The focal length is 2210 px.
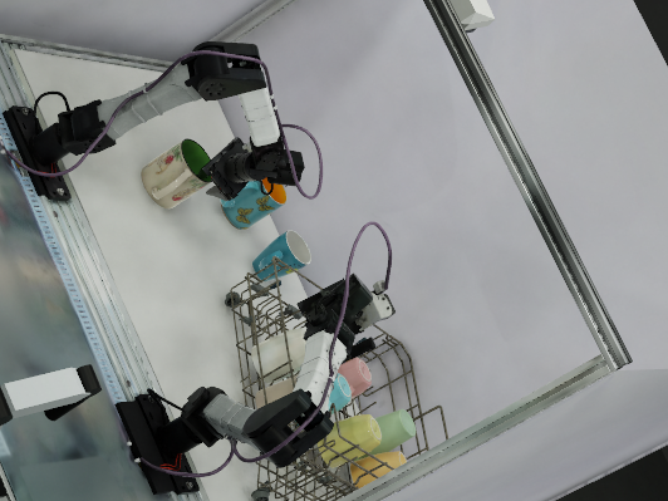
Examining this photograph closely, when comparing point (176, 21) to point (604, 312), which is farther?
point (176, 21)

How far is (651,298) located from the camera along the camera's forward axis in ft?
14.53

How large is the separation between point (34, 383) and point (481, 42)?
1640 mm

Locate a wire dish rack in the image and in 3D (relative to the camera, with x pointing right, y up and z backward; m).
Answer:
(263, 495), at (-0.133, -0.461, -4.168)

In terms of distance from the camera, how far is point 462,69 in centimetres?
344.7

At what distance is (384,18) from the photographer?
4729 millimetres

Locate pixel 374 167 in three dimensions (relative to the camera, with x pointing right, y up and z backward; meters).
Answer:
(0.087, 0.177, -4.736)

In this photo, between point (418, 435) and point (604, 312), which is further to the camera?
point (418, 435)

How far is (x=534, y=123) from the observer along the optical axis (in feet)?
14.95

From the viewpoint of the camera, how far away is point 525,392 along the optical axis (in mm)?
4558

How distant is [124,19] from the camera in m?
4.61

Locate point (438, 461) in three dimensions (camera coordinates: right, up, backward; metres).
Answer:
(0.164, -0.330, -3.469)

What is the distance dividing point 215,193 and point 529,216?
65.1 centimetres

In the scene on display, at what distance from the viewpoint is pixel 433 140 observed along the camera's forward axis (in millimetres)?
4668

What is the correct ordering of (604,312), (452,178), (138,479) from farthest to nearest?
(452,178)
(138,479)
(604,312)

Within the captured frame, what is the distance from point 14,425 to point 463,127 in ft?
4.41

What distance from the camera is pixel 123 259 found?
4.25 meters

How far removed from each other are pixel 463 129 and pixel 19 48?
3.095 feet

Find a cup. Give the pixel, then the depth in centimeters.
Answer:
(181, 162), 441.4 centimeters
